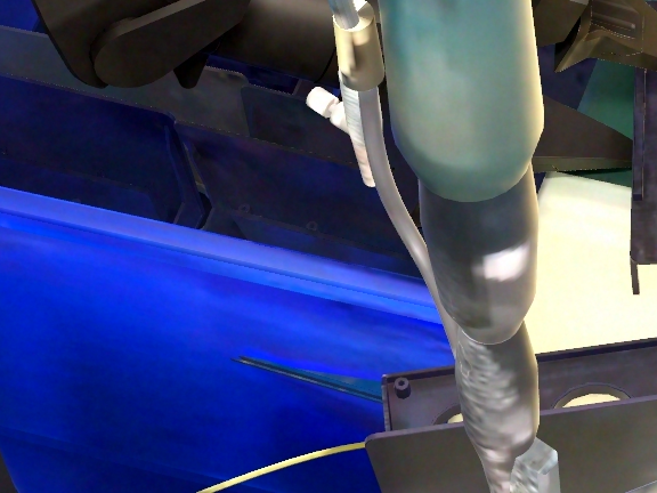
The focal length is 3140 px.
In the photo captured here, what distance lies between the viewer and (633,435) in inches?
49.15

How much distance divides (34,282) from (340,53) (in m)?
0.769

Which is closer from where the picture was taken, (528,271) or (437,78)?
(437,78)

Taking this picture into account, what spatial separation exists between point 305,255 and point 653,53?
0.229 meters

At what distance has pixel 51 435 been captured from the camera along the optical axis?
1780 mm

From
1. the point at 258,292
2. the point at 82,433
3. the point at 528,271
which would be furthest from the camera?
the point at 82,433

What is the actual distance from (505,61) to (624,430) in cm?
44.3

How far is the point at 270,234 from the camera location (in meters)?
1.614

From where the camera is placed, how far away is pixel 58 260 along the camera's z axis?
1.574 metres

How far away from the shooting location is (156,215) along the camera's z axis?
166.8cm

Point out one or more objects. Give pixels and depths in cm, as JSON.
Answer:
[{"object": "yellow wire", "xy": [228, 482], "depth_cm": 128.5}, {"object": "hanging screwdriver", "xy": [448, 85], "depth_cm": 82.6}]

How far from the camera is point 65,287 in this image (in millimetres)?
1598

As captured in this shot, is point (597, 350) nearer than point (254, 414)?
Yes

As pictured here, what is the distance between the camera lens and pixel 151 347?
5.343 feet

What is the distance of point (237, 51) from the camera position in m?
1.316

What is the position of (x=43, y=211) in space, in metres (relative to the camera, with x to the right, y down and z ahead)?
(-0.137, -0.017, 1.513)

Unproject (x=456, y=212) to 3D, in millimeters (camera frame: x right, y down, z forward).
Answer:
(36, -9, 884)

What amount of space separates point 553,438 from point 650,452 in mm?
44
